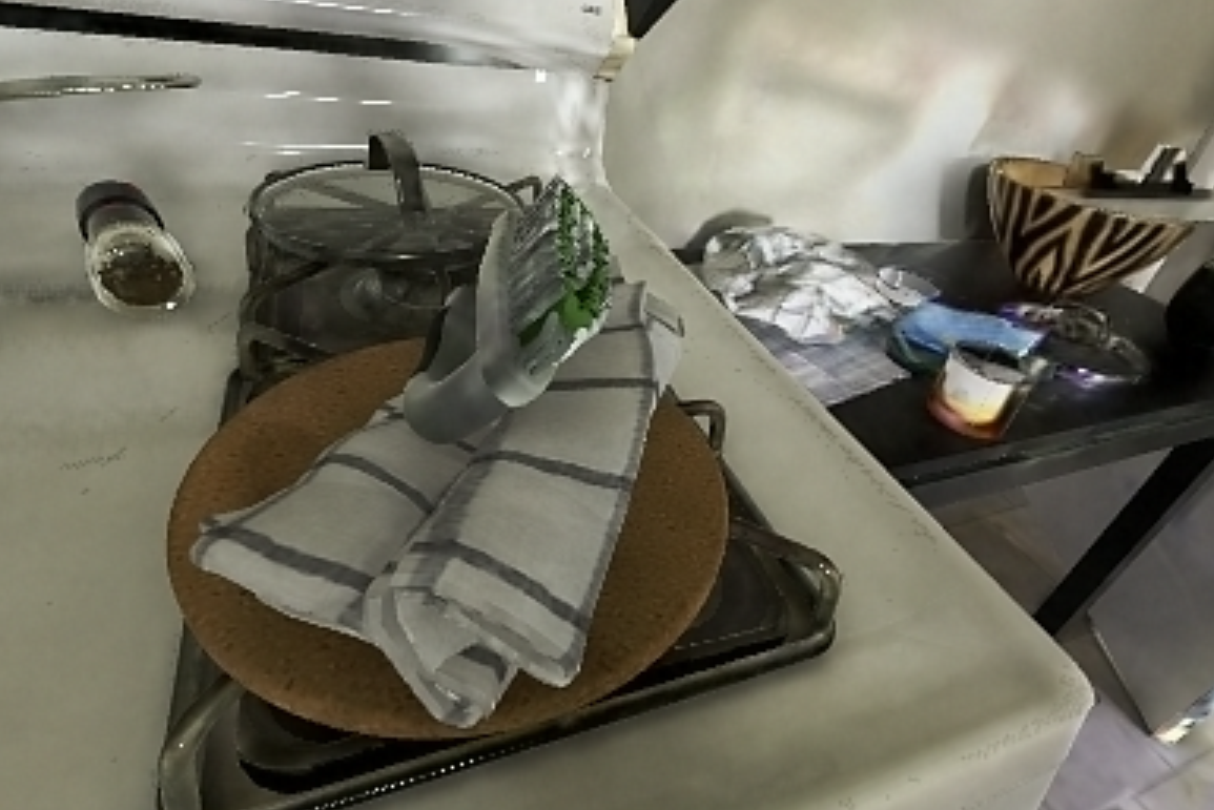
Can you tell me which is farther away, the glass pot lid near (424, 222) or the scrub brush? Answer: the glass pot lid
the spice grinder jar near (137, 244), width Answer: about 1.9 inches
Could you work out the distance between the white checked kitchen towel near (436, 524) and the scrub brush near (468, 345)? Answer: about 3.6 inches
